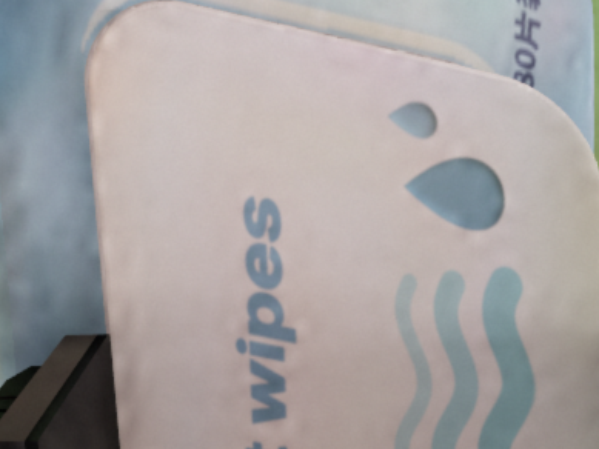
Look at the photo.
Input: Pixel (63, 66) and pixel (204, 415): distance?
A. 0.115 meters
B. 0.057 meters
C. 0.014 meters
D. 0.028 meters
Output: B. 0.057 meters
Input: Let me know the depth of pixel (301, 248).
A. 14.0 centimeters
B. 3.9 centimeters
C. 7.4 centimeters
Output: A. 14.0 centimeters
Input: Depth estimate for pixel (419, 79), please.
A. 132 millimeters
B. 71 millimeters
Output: A. 132 millimeters
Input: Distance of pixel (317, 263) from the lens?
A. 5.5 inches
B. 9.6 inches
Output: A. 5.5 inches
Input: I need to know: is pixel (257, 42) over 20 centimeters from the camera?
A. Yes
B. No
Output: B. No
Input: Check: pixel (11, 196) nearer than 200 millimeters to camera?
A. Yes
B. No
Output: A. Yes
